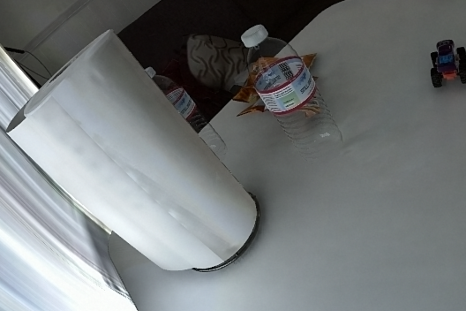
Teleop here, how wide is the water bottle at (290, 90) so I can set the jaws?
~5.9 cm
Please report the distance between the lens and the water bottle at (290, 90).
~37.5 cm
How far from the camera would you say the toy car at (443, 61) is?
~39.0 cm
